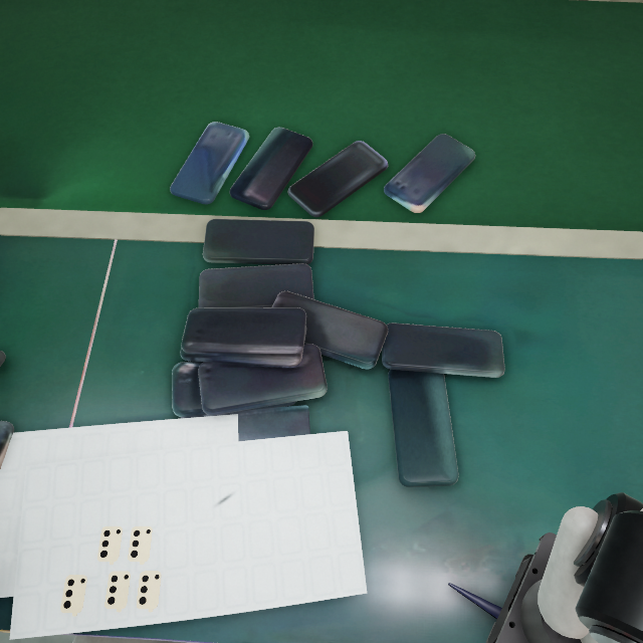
Query: Could you estimate how far the navy tweezers at (479, 603) is from the camera, in millimeters? Return JSON.
Result: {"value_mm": 543}
Query: Which is closest to the camera between pixel (554, 409) and the dark rounded slab at (432, 167)? Return JSON.
Result: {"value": "pixel (554, 409)"}
Query: Tell me which of pixel (266, 99) and the white sheet at (240, 560) sits nearer to the lens. Return JSON.
Result: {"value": "white sheet at (240, 560)"}
